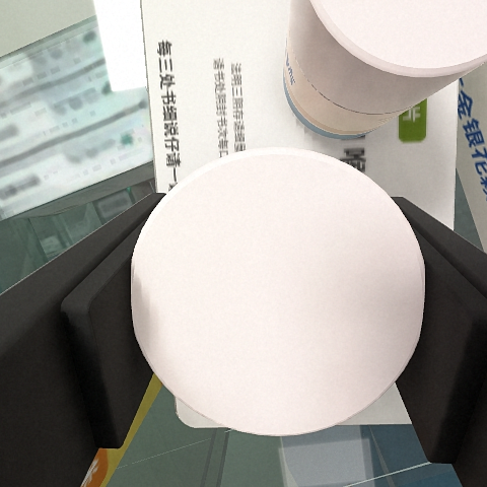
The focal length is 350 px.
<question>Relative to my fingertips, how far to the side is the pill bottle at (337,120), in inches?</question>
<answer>0.6 inches right</answer>
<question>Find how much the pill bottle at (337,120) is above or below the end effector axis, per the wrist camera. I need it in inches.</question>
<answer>1.0 inches up</answer>
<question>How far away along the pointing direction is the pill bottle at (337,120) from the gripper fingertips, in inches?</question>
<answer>1.1 inches</answer>
